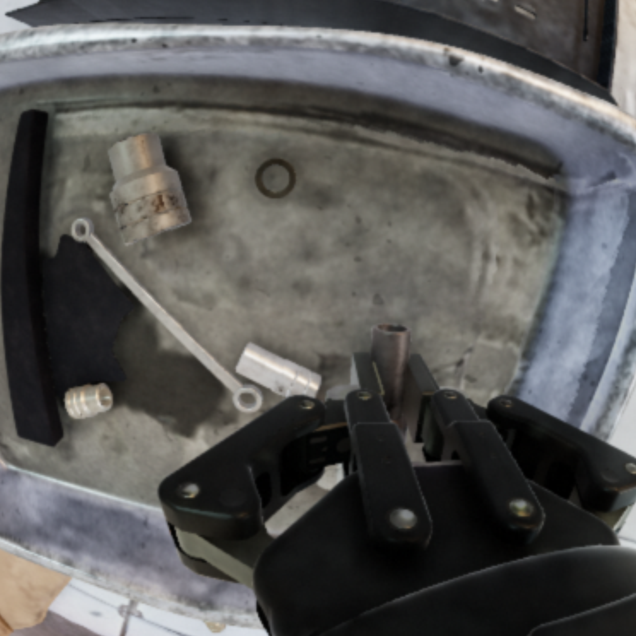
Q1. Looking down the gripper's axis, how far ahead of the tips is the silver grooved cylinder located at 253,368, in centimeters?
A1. Still 0.9 cm.

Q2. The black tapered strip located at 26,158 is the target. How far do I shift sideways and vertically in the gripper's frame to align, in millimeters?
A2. You'd move 171 mm to the left and 108 mm up.

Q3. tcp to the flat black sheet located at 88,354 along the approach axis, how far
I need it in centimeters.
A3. Approximately 2.3 cm.

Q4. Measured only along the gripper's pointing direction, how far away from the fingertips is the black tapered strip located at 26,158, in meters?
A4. About 0.011 m.

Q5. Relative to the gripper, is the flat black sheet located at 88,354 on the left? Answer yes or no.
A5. yes

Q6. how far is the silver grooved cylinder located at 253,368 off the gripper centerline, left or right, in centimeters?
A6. 5.8 cm to the left, approximately.

